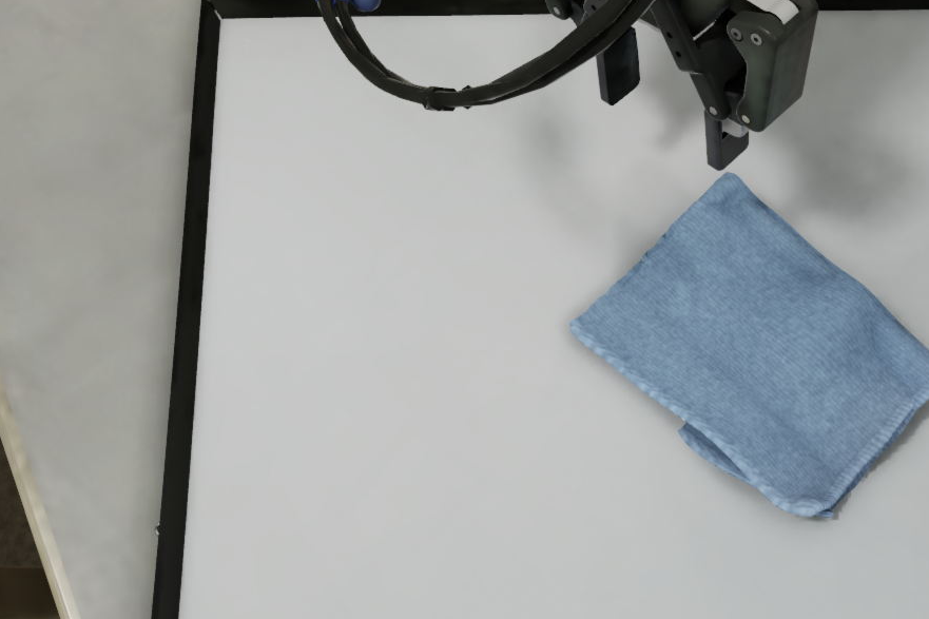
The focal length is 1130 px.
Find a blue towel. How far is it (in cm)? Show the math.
Location: (819, 384)
Endpoints: (653, 246), (874, 460)
Apparent size = √((874 − 653)² + (460 − 246)²) = 308 px
True size ≈ 14.4 cm
Depth = focal length × true size / apparent size = 1130 × 14.4 / 308 = 52.8 cm
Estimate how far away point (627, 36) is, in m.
0.53
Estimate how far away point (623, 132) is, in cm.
62.5
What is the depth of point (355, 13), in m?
0.65
